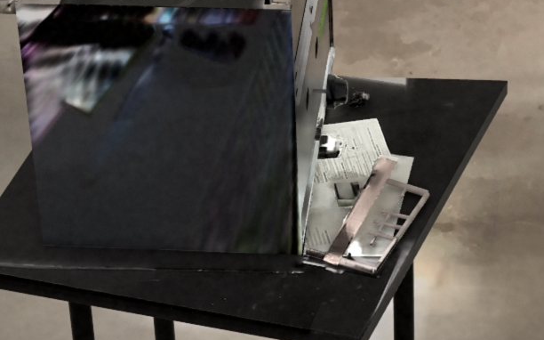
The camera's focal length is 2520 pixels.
Question: The small grey block @ column 344, row 193 closer than 1.9 m to the lens? Return JSON.
Answer: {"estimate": false}

Question: Tell me the distance from the viewpoint to the large metal box @ column 219, row 128. Answer in meters. Return JSON.
Answer: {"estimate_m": 3.2}

Question: Estimate the camera's range to the point at column 253, row 220. Answer in meters. Return JSON.
Answer: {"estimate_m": 3.3}

Question: Between the large metal box @ column 219, row 128 and the point at column 327, row 15, what's the distance in meters? Return JSON.
Answer: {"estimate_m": 0.5}

Question: What's the camera depth reading for the point at column 197, row 40 in meters? Return JSON.
Answer: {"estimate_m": 3.2}

